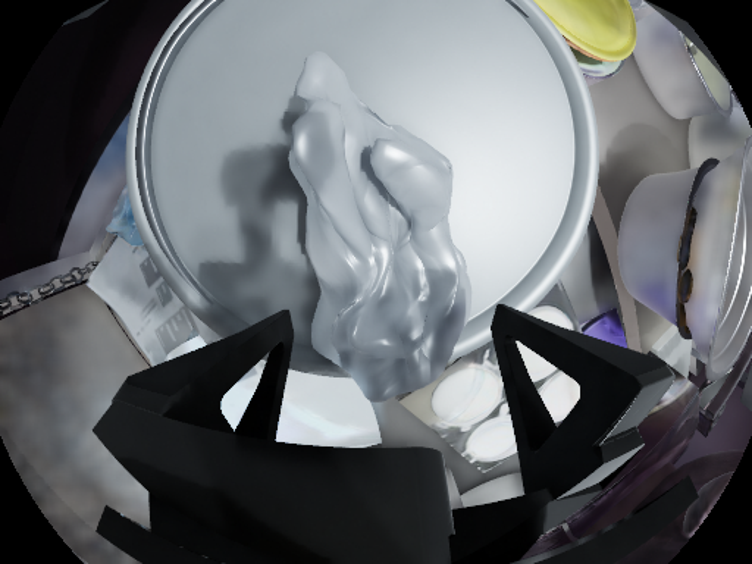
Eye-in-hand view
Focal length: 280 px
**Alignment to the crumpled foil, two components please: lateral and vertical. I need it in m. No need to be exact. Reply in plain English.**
Adjust 0.00 metres to the left and 0.04 metres up.

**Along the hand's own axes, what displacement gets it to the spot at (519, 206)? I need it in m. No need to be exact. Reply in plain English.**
In the end effector's own frame, reaching the spot at (519, 206) takes a move of 0.09 metres to the right, 0.03 metres up and 0.08 metres forward.

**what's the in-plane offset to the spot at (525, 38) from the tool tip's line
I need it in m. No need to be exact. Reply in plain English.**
Go 0.11 metres to the right and 0.17 metres up.

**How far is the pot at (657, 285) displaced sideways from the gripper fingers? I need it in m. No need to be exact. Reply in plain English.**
Estimate: 0.41 metres to the right.

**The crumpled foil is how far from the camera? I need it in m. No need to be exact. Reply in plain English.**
0.13 metres, roughly.

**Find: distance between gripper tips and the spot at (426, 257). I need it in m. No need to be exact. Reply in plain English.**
I'd put it at 0.04 metres.

